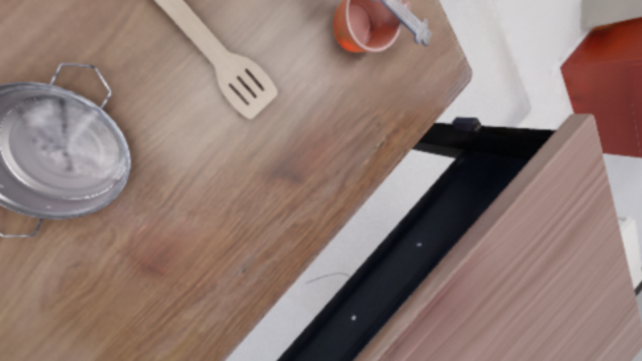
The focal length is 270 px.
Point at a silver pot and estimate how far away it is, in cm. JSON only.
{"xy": [73, 169], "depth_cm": 22.5}
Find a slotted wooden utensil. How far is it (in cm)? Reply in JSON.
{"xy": [229, 62], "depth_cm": 23.5}
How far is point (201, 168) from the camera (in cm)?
26.1
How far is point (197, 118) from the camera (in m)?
0.247
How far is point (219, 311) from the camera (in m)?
0.315
